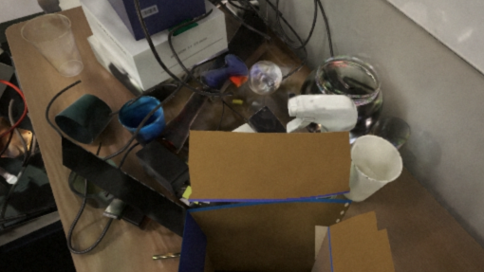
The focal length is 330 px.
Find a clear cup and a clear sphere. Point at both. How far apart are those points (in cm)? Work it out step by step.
Clear cup: pixel (53, 48), depth ≈ 68.8 cm
Clear sphere: pixel (269, 83), depth ≈ 63.5 cm
Offset across the image ≈ 45.6 cm
Depth offset = 68.8 − 63.5 = 5.3 cm
Total distance = √(offset across the image² + depth offset²) = √(45.6² + 5.3²) = 45.9 cm
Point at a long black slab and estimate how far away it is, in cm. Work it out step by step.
Pixel: (153, 198)
Edge pixels: (116, 197), (129, 175)
Apparent size = √((129 − 116)² + (197 − 175)²) = 26 px
Real size ≈ 4.3 cm
Depth = focal length × real size / apparent size = 330 × 4.3 / 26 = 54.6 cm
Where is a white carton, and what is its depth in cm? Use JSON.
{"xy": [145, 65], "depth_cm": 63.3}
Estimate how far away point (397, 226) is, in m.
0.594
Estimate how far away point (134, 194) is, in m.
0.540
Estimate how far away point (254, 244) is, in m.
0.456
